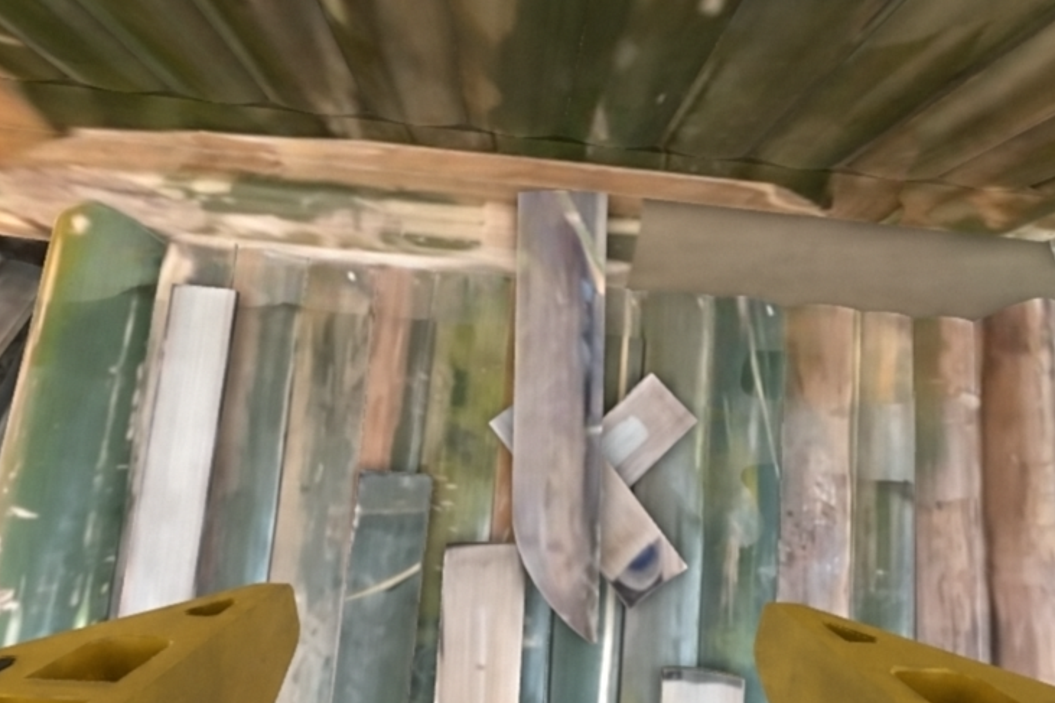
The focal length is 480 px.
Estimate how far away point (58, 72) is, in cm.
26.1
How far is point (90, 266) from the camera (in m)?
0.308
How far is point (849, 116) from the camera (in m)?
0.225
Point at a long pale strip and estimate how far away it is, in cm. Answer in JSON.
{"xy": [189, 318], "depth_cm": 31.3}
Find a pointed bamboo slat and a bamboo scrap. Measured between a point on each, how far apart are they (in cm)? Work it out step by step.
Pointed bamboo slat: pixel (576, 402), depth ~ 29.7 cm
Bamboo scrap: pixel (365, 625), depth ~ 30.1 cm
Offset across the image ~ 19.3 cm
Depth offset = 30.1 - 29.7 = 0.4 cm
Distance = sqrt(offset across the image**2 + depth offset**2) = sqrt(19.3**2 + 0.4**2) = 19.3 cm
